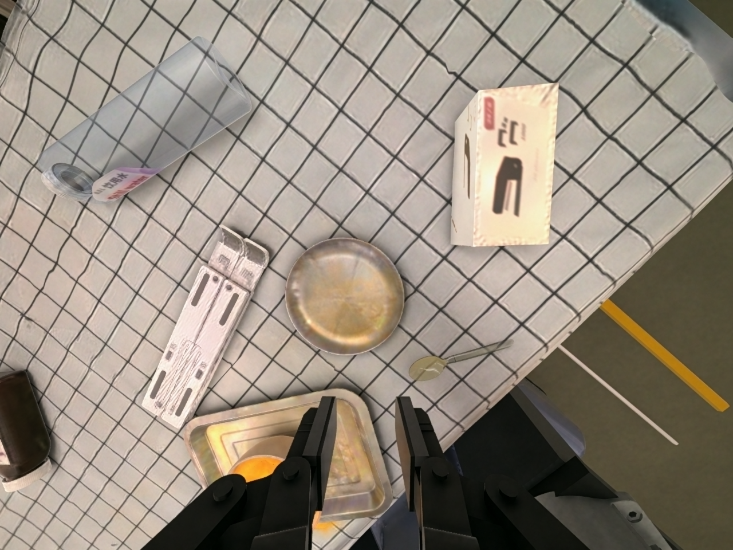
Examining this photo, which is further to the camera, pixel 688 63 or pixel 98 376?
pixel 98 376

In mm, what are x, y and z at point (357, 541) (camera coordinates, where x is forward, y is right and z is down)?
(546, -22, 613)

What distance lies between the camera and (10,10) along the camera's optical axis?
0.609m

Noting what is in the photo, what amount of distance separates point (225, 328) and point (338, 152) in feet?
0.805

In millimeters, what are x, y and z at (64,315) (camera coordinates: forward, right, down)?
(328, -417, 56)

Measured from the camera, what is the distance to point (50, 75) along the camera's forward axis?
273 millimetres

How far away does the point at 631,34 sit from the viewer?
8.66 inches

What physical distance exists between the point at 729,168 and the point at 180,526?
1.514 ft

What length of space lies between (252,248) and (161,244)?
4.99 inches

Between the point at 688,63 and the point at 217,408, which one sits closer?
the point at 688,63

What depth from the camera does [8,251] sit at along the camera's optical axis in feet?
1.048

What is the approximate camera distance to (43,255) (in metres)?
0.317

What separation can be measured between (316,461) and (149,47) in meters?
0.424

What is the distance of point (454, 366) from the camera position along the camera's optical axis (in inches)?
11.26

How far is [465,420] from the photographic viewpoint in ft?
0.975

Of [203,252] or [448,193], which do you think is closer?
[448,193]

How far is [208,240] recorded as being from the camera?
11.44 inches
